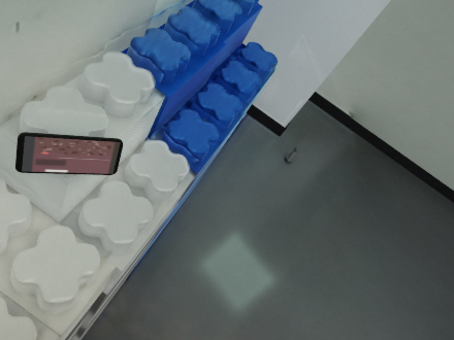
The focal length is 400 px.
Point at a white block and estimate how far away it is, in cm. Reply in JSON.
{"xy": [116, 203], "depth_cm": 77.6}
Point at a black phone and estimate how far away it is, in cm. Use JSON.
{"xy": [56, 154], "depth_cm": 62.0}
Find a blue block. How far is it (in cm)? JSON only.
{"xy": [194, 51], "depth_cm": 96.3}
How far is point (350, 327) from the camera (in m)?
1.78
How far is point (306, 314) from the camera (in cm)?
172.9
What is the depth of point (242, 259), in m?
1.76
